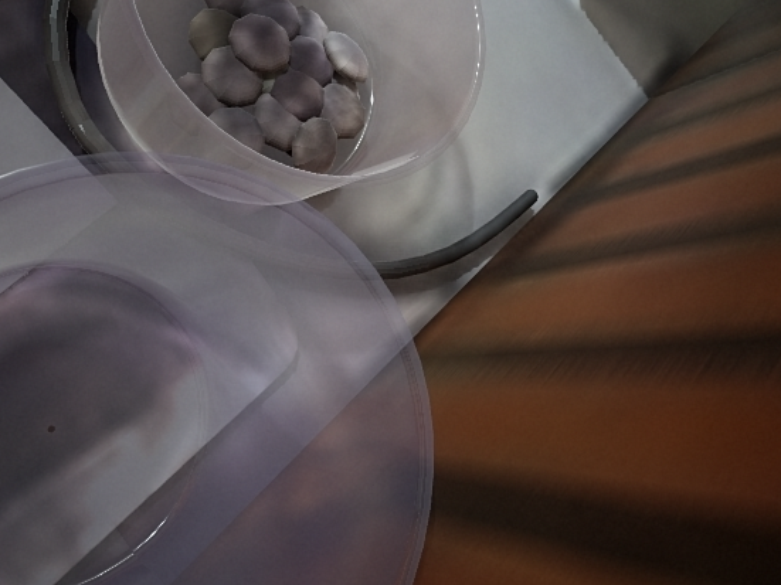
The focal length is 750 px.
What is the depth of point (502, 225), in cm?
16.1
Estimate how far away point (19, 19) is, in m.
0.122
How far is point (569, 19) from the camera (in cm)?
19.4
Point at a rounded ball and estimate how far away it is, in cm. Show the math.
Position in the image: (216, 50)
Opposite edges: (192, 19), (231, 107)
Span in the image = √((231 − 192)² + (107 − 19)²) = 96 px
True span ≈ 1.7 cm
Depth = focal length × true span / span in the image = 750 × 1.7 / 96 = 13.3 cm
